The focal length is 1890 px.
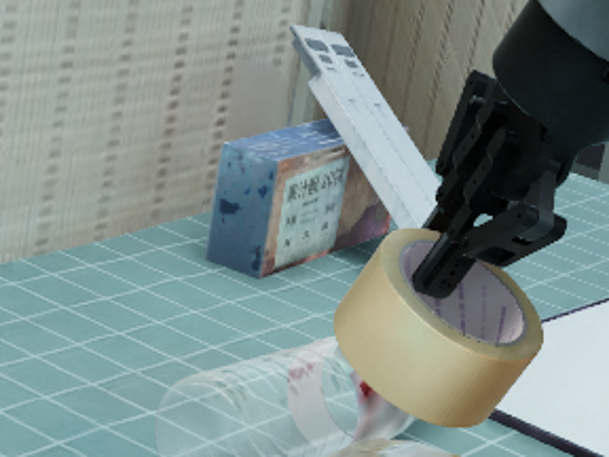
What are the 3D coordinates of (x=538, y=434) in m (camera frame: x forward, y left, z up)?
(1.143, -0.141, -0.124)

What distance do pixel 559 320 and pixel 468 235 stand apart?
16.12 inches

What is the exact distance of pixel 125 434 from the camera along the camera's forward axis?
104.7cm

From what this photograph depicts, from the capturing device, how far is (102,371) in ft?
3.702

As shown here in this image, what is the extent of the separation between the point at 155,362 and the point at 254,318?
0.405 ft

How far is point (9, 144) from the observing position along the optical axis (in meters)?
1.279

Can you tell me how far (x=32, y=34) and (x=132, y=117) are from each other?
0.145 metres

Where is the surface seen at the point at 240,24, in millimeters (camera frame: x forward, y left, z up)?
(1469, 50, 159)

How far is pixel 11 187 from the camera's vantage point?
1295mm

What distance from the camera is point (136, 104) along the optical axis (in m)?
1.388

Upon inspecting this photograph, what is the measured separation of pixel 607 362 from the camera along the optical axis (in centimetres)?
128.3

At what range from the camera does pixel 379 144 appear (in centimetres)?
138.9

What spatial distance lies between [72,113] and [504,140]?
0.469 meters

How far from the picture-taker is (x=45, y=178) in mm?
1324

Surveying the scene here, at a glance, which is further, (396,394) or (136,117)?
(136,117)
